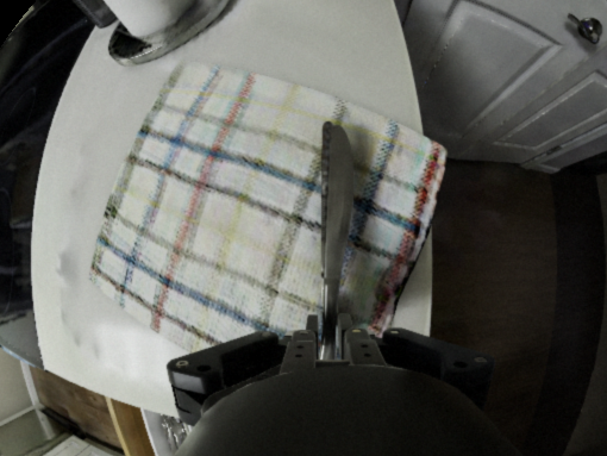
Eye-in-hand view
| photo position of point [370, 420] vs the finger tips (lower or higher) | Lower. |
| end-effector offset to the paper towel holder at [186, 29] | Left: 152mm; up: 296mm; forward: 20mm. |
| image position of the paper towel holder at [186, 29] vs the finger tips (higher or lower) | Higher. |
